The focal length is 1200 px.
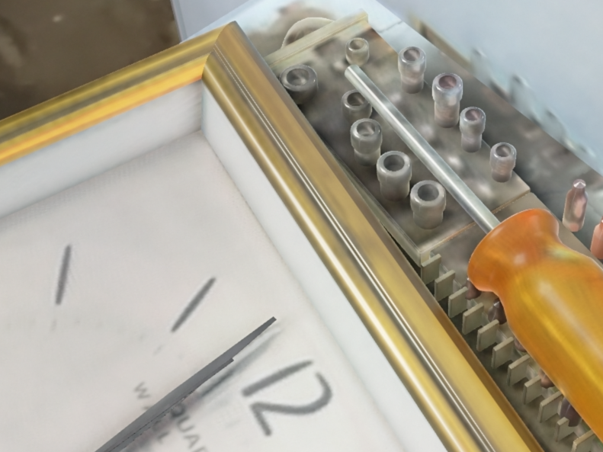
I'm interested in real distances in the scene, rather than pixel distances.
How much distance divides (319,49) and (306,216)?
92 mm

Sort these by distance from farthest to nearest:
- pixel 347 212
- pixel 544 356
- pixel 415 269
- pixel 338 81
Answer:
1. pixel 338 81
2. pixel 415 269
3. pixel 347 212
4. pixel 544 356

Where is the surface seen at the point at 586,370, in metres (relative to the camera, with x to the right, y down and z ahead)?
(0.074, 0.038, 0.311)

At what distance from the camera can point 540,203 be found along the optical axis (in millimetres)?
376

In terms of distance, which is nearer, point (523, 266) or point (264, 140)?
point (523, 266)

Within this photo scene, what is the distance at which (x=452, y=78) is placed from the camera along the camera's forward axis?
1.262 ft

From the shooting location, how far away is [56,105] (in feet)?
1.258

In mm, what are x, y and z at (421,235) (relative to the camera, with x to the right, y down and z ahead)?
(37, 3, 371)

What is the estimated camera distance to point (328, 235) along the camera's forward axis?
345 millimetres

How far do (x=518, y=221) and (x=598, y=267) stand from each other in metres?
0.025

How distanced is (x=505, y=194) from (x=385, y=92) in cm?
5.8

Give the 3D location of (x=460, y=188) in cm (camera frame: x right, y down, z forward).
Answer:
(4.8, -1.1, 35.8)

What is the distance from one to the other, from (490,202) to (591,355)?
0.259 ft

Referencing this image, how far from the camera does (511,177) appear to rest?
38.1 centimetres

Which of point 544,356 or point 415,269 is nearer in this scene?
point 544,356

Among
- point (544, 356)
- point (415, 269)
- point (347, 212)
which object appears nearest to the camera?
point (544, 356)

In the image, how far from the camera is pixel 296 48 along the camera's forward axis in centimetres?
42.1

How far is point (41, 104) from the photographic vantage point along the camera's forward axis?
0.387 metres

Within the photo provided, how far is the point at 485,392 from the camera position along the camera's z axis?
314 mm

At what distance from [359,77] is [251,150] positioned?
46 millimetres

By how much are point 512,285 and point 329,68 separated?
12.0 centimetres

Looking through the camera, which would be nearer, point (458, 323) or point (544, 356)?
point (544, 356)

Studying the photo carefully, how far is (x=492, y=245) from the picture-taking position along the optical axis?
33.4 cm
